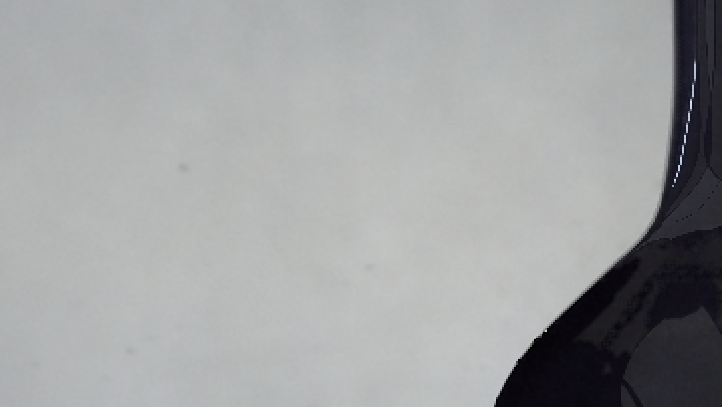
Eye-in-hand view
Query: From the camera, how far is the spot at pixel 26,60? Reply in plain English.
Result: 27.5 centimeters from the camera.
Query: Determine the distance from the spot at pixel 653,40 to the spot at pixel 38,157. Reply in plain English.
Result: approx 10.2 centimeters
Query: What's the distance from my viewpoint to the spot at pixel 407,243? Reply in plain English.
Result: About 29.2 centimeters.
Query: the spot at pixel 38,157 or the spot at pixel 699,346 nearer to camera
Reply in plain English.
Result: That's the spot at pixel 699,346.
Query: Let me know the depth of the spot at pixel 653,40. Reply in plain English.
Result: That's 27.4 centimeters.
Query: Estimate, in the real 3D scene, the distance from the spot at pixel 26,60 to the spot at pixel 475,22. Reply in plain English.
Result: Around 7.1 centimeters.
